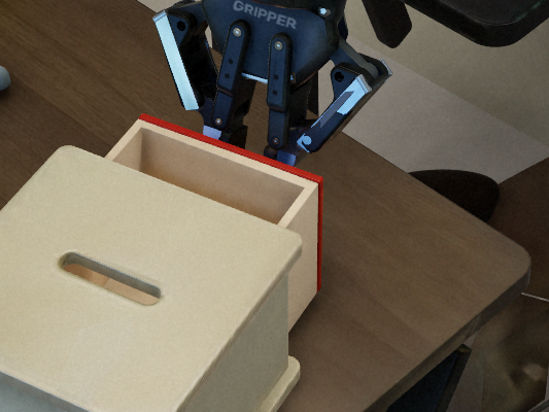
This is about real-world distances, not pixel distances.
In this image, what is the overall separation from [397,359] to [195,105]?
0.18m

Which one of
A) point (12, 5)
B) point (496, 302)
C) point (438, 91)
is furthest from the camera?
point (438, 91)

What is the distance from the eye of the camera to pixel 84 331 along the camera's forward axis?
913 mm

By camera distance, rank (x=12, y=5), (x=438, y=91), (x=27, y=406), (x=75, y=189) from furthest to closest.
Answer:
1. (x=438, y=91)
2. (x=12, y=5)
3. (x=75, y=189)
4. (x=27, y=406)

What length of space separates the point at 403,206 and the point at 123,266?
0.779 feet

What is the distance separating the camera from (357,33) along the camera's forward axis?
2301 millimetres

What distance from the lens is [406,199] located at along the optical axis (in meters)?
1.12

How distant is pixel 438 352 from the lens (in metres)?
1.05

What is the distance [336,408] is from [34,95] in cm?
31.9

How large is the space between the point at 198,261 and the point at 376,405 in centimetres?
14.7

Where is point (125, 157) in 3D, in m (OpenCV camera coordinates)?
(-0.082, -0.027, 1.029)

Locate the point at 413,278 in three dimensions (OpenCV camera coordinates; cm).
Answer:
(8.0, 4.2, 108.0)

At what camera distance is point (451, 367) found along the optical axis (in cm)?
107.0

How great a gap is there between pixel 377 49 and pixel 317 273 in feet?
4.11

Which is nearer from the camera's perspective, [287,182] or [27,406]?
[27,406]

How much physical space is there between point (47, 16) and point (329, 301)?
0.32m

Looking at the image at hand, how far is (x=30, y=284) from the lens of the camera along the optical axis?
0.93m

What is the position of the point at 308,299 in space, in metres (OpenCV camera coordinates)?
(0.019, 0.052, 1.052)

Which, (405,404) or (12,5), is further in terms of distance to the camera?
(12,5)

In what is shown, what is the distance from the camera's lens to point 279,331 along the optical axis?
0.99 metres

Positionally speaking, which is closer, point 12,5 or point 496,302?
point 496,302

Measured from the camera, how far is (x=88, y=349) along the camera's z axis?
0.90 metres

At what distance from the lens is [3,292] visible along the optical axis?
0.93 metres
